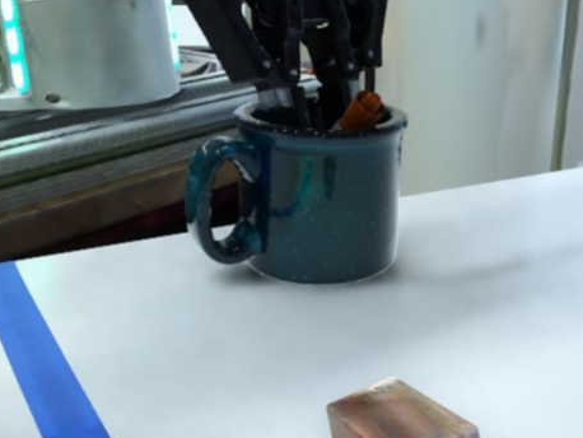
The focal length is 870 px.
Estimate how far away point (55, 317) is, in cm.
45.5
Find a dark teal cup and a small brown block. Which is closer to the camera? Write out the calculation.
Dark teal cup: at (329, 197), depth ≈ 48.5 cm
Small brown block: at (401, 425), depth ≈ 33.8 cm
Compare the depths: 33.8 < 48.5
Closer: small brown block
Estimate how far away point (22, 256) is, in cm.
61.3
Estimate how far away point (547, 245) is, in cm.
58.2
